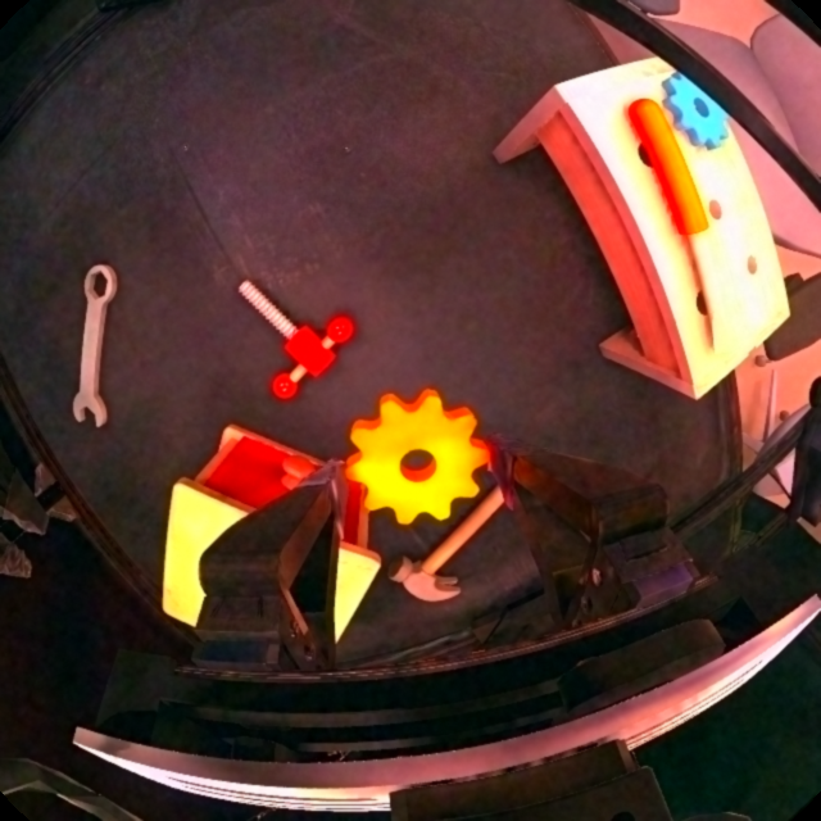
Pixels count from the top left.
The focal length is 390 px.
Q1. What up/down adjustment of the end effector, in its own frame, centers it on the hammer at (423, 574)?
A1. 0.22m down

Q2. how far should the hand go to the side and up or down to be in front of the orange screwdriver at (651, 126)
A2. 0.13m right, 0.15m up

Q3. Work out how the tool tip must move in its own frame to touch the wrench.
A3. 0.29m left, 0.00m up, 0.17m forward

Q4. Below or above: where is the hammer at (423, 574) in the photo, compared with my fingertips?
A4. below

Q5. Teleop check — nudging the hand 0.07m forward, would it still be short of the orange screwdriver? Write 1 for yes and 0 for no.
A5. 0

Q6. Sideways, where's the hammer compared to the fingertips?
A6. 0.02m right

